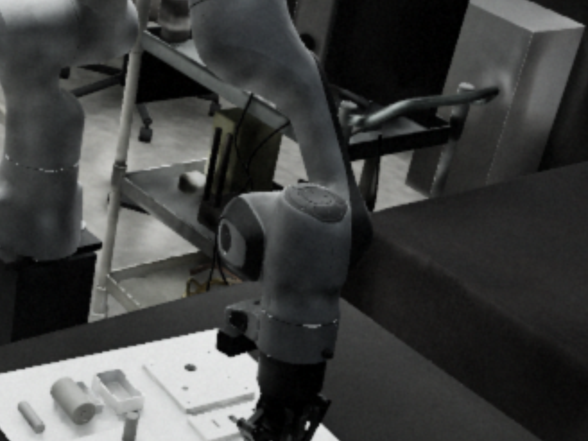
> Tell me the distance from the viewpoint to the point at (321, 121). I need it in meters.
1.39
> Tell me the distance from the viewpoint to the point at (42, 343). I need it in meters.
1.61
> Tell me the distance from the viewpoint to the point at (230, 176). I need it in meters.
2.86
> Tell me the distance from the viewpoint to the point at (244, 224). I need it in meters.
1.31
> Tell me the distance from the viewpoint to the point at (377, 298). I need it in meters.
2.15
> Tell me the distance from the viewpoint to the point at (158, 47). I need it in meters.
2.66
